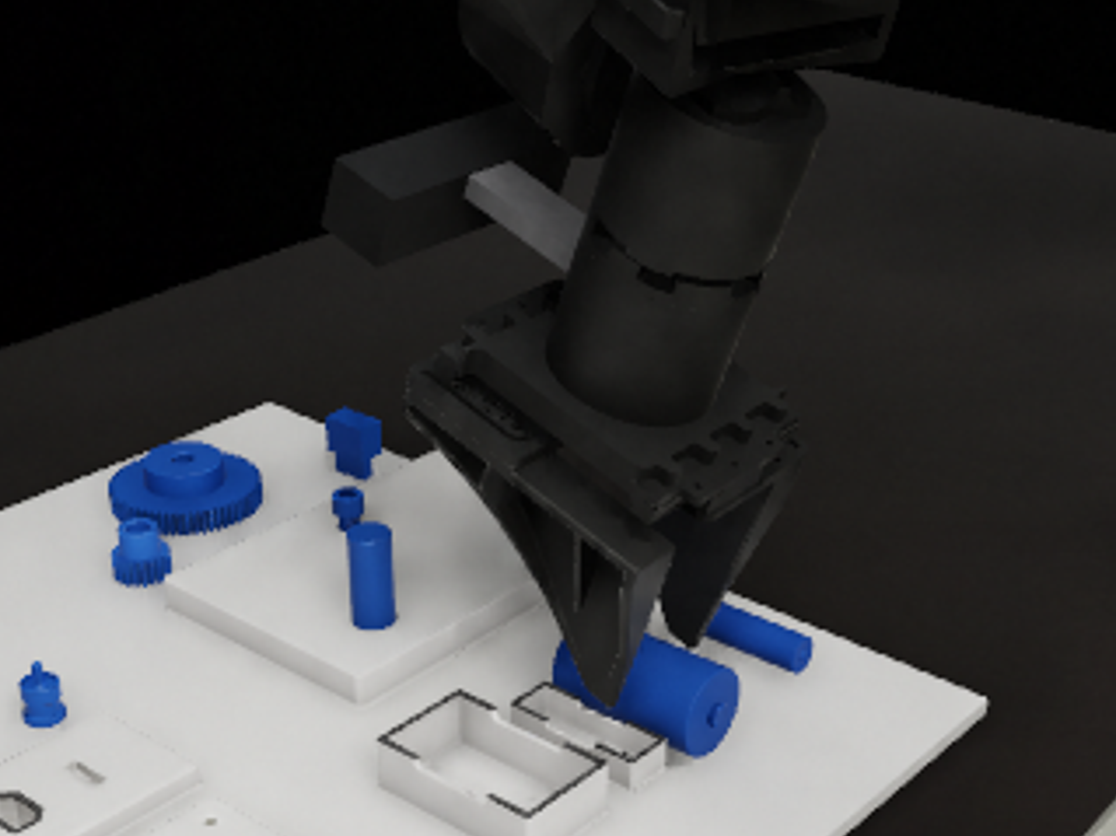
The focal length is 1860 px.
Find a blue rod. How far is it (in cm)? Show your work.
Position in the image: (379, 582)
Edges: (370, 522), (370, 628)
Apparent size = 628 - 522 = 106 px
Actual size ~ 3.9 cm
Depth = focal length * actual size / apparent size = 1860 * 3.9 / 106 = 68.4 cm
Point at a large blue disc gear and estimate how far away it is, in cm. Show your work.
Position in the image: (173, 473)
Edges: (109, 487), (262, 487)
Apparent size = 262 - 109 = 153 px
Actual size ~ 6.2 cm
Depth = focal length * actual size / apparent size = 1860 * 6.2 / 153 = 75.4 cm
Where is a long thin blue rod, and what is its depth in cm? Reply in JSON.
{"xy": [725, 624], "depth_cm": 69.3}
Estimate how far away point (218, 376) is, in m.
0.911
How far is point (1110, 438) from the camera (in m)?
0.892
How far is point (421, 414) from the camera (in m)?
0.597
